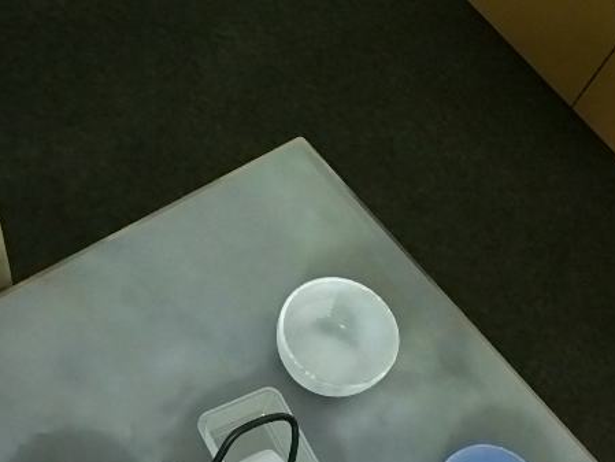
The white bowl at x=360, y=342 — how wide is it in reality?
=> 0.149m
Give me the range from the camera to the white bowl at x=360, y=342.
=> 1.134m
